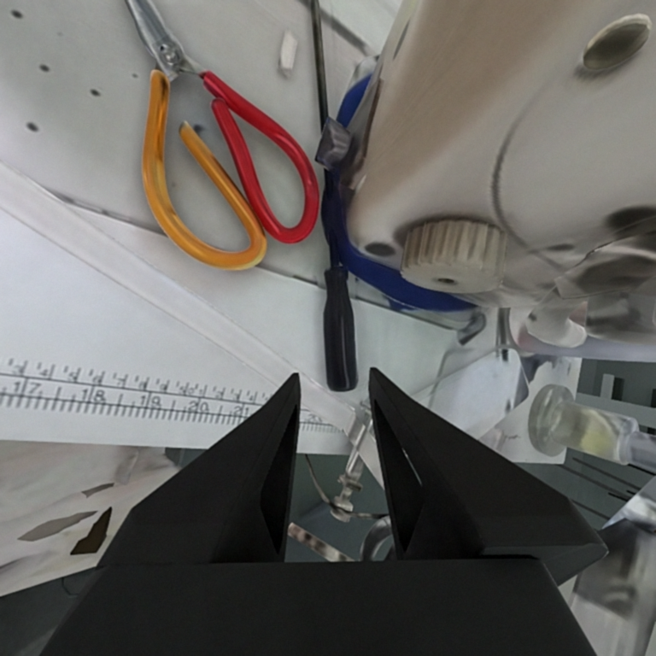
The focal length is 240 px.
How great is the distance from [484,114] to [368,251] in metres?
0.084

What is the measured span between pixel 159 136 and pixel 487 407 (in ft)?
1.045

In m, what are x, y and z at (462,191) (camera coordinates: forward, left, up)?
(0.085, -0.049, 0.049)

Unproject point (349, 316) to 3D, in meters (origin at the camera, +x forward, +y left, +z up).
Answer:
(0.159, -0.015, 0.008)

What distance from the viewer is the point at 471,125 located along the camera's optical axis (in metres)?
0.067

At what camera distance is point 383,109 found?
9.2 cm

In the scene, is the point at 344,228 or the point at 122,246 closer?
the point at 122,246

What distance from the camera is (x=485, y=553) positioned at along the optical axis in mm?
35

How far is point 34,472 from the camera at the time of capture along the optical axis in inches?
7.36

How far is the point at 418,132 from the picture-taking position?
0.081 m

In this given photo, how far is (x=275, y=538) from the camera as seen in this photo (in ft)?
0.257

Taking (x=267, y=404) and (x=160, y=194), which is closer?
(x=267, y=404)

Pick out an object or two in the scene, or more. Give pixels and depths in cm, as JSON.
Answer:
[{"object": "black handled screwdriver", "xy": [343, 333], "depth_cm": 15.8}, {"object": "white flat strip", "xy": [131, 268], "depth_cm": 12.8}, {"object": "small white block", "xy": [291, 43], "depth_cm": 15.6}, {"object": "sewing machine dial", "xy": [437, 253], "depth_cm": 9.5}]

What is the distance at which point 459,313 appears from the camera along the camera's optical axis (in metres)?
0.212

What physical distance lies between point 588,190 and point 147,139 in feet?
0.615

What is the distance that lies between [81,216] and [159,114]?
67 millimetres

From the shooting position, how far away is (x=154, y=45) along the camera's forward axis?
4.88 inches

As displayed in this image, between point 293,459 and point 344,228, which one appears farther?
point 344,228
